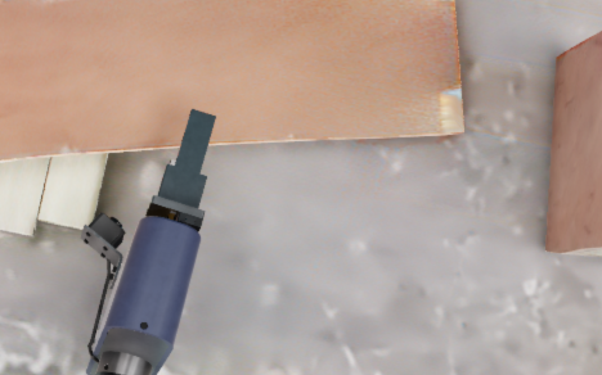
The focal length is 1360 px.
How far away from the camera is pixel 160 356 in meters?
0.935

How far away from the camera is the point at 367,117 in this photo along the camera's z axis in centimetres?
109.6

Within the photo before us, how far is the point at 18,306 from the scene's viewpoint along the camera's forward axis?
1070 mm

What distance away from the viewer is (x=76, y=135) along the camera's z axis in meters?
1.031

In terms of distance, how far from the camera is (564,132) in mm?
1107

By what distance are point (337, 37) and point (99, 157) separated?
21.3 cm

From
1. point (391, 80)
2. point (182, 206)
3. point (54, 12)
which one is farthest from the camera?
point (391, 80)

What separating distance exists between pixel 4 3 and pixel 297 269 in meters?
0.311

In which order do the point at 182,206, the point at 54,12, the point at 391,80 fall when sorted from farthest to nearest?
1. the point at 391,80
2. the point at 54,12
3. the point at 182,206

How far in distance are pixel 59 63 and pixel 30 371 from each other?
0.797 ft

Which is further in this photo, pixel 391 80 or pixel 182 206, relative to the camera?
pixel 391 80

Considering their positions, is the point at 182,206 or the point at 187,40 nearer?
the point at 182,206

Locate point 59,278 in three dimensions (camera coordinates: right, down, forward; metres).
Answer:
(-0.190, 0.072, 1.076)

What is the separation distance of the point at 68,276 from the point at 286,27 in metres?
0.263

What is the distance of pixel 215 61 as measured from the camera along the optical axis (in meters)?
1.065

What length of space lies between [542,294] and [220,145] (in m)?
0.295

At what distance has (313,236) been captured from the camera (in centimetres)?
110.6

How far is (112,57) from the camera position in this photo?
1.044 metres

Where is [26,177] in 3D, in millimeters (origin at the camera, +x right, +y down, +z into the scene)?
(-214, -8, 1061)

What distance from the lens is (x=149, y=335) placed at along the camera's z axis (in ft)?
2.942

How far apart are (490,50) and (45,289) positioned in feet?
1.366

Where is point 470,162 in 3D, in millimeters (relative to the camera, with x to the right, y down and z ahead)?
(141, -21, 1130)
